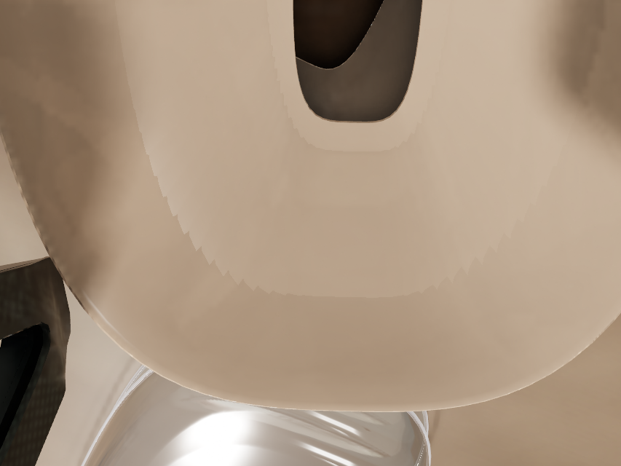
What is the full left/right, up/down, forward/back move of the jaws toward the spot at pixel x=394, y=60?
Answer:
10 mm right, then 32 mm up, then 33 mm forward
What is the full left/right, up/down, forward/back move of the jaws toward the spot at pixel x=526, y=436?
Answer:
56 mm right, then 82 mm down, then 52 mm forward
